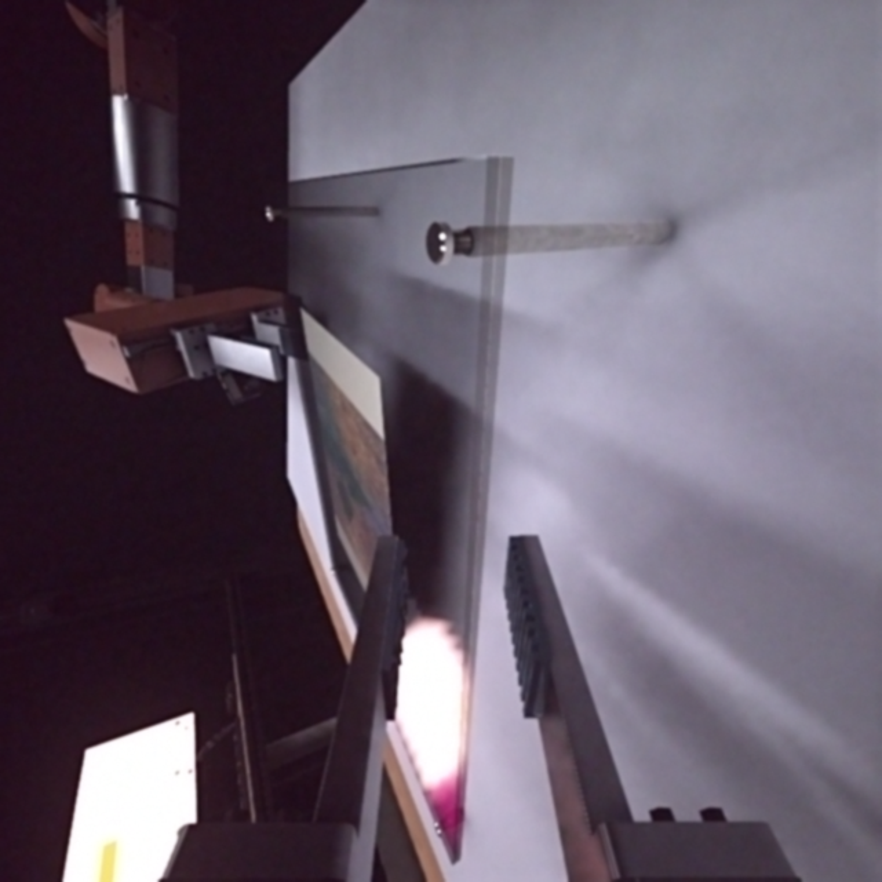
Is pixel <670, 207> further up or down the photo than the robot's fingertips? In the photo, pixel <670, 207> appears further up.
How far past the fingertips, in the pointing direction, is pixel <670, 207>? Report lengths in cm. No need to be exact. Pixel <670, 207> is 3 cm ahead.
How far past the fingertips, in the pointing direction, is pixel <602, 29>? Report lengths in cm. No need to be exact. Pixel <602, 29> is 7 cm ahead.
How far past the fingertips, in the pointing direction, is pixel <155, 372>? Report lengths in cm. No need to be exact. Pixel <155, 372> is 19 cm ahead.
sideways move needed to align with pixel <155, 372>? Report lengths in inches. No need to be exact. 8 in to the left, more or less.
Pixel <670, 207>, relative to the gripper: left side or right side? Going by the photo, right.
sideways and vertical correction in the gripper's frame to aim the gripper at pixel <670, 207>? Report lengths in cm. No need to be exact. To center pixel <670, 207> on the tool axis, the gripper moves 6 cm to the right and 10 cm up.
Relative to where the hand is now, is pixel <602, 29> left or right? Right, I think.
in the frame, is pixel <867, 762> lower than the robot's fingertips Yes.
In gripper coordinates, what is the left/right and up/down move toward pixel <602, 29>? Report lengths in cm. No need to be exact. Go 4 cm to the right and 15 cm up.
